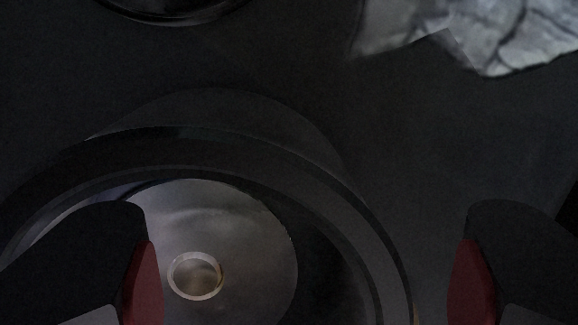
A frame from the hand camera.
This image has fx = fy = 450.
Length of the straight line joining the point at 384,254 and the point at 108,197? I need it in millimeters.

about 192 mm

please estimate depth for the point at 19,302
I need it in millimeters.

about 106 mm

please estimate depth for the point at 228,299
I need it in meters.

about 0.330 m

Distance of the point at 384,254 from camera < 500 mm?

yes

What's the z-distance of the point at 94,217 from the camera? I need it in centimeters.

about 13.7 cm

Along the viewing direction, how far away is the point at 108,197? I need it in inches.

about 12.0 in

